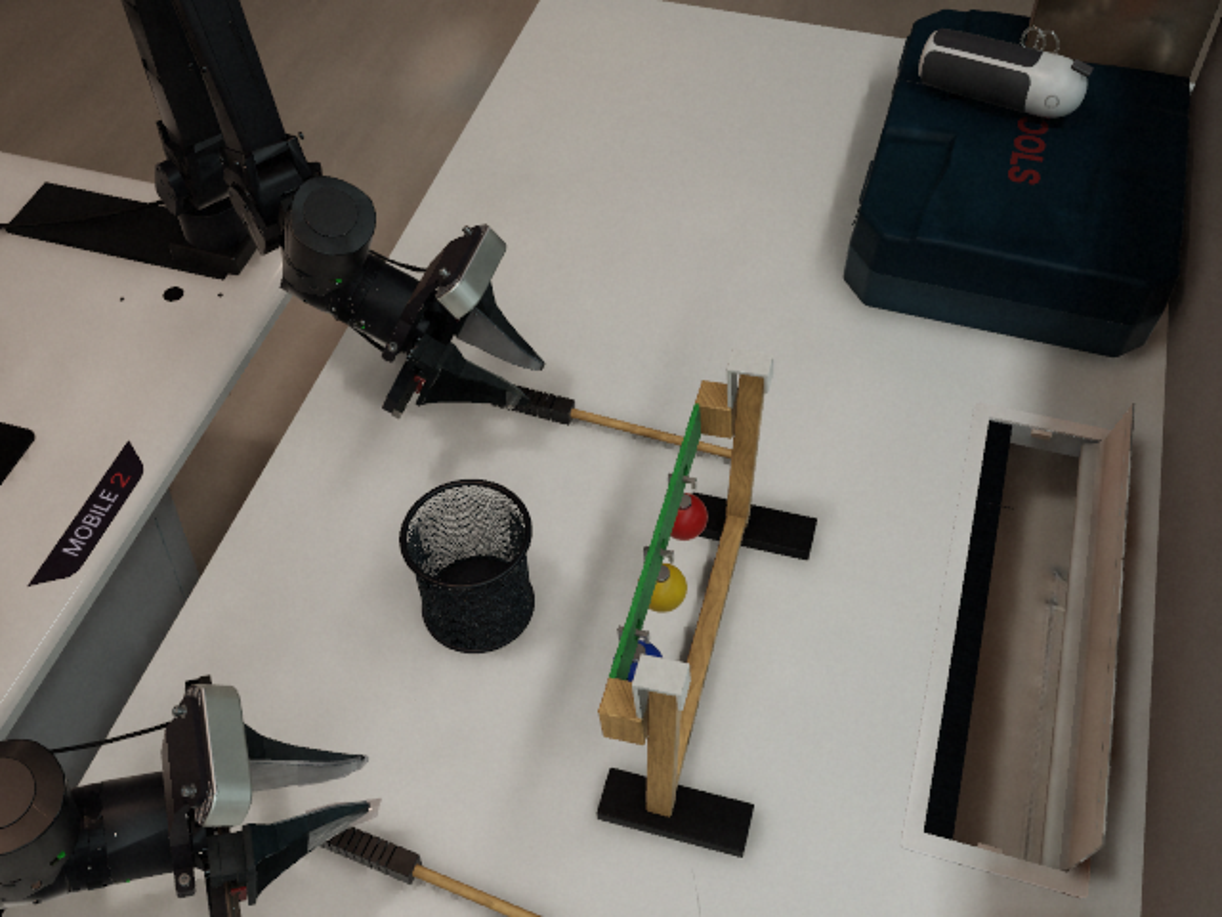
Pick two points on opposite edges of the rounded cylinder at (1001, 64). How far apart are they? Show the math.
Actual size ≈ 14.6 cm
Edge pixels: (926, 42), (1086, 90)
Size in the image = sqrt((1086 - 926)^2 + (90 - 42)^2) = 167 px
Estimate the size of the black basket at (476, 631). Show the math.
Actual size ≈ 12.9 cm
Edge pixels: (464, 479), (469, 653)
Size in the image = sqrt((469 - 464)^2 + (653 - 479)^2) = 174 px
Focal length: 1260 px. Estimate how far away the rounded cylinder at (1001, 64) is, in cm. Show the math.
Depth = focal length * actual size / size in the image = 1260 * 14.6 / 167 = 110.2 cm
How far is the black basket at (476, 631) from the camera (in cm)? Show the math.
Depth = focal length * actual size / size in the image = 1260 * 12.9 / 174 = 93.4 cm
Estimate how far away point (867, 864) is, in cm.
82.6
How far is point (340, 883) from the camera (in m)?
0.823
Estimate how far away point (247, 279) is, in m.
1.166
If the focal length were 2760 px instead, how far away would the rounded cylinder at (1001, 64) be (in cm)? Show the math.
Depth = focal length * actual size / size in the image = 2760 * 14.6 / 167 = 241.3 cm
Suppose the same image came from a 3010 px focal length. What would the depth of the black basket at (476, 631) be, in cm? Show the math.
Depth = focal length * actual size / size in the image = 3010 * 12.9 / 174 = 223.2 cm
